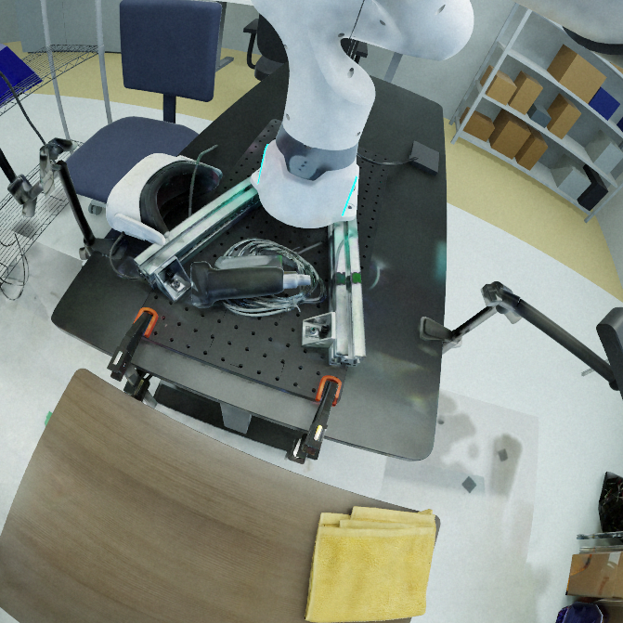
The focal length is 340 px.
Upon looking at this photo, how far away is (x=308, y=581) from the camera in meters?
0.381

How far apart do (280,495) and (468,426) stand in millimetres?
1142

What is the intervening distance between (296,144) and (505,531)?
1582 millimetres

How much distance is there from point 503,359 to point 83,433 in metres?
1.695

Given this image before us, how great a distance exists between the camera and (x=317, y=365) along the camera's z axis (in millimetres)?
464

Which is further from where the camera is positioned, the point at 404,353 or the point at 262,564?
the point at 404,353

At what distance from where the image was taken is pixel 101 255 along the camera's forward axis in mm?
480

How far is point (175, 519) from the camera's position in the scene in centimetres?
38.8

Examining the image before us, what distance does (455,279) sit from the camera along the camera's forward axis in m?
1.691

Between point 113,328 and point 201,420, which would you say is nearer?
point 113,328

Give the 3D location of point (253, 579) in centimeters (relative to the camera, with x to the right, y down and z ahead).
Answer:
(-8.4, 36.7, 36.8)

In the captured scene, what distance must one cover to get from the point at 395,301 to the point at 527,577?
1.510 meters

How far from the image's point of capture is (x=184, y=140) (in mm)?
1086

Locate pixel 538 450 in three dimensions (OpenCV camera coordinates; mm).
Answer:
(1082, 675, 1304)

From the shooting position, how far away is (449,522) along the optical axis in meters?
1.089

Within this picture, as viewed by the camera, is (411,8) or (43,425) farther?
(43,425)

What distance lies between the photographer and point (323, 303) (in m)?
0.514
